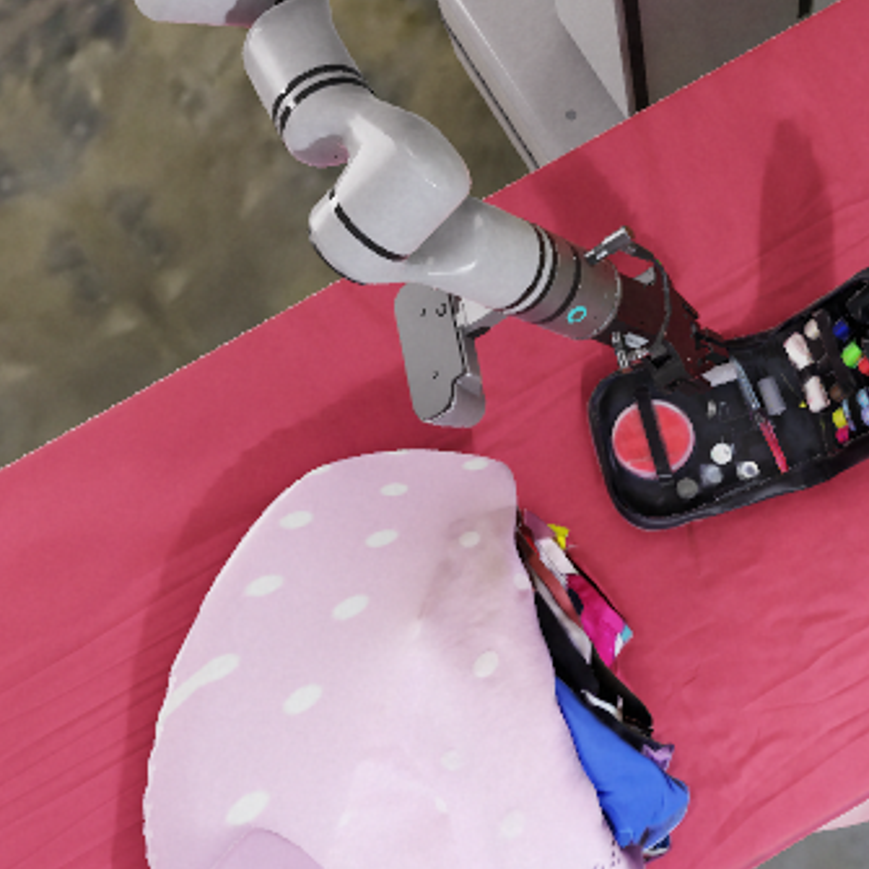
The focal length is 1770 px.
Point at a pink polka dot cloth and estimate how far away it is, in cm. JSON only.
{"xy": [452, 844], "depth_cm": 109.8}
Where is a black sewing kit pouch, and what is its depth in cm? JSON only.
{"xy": [831, 367], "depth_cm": 122.1}
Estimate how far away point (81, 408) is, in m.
2.162
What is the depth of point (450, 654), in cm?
113.2
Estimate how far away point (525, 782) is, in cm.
111.2
